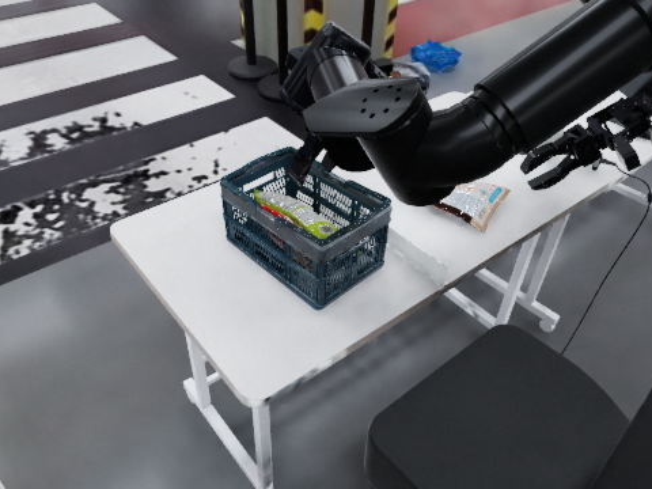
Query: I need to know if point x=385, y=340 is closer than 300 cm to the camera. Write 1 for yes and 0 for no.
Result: 1
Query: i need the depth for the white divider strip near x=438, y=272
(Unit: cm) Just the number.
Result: 116
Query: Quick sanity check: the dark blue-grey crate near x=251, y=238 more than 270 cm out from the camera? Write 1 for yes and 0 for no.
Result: 0
